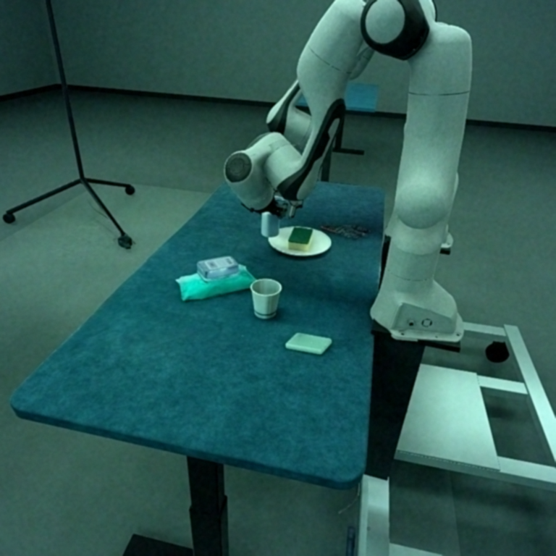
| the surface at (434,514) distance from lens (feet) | 5 |
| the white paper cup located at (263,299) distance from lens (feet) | 3 |
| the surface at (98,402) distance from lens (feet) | 3 |
